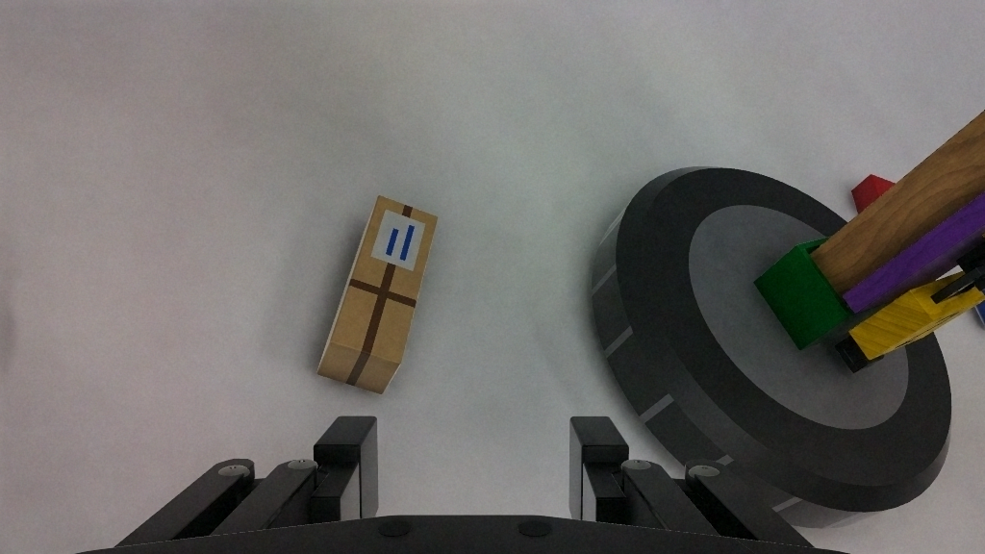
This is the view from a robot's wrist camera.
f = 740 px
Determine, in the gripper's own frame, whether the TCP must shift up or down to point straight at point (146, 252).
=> up
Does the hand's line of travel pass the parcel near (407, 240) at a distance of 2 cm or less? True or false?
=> false
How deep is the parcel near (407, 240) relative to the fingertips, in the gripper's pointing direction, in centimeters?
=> 12.3 cm
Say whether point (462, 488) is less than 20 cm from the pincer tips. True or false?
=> true
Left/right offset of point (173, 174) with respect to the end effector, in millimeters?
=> left: 110 mm
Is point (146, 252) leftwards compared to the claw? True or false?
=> true
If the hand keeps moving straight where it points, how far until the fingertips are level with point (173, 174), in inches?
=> 5.2 in
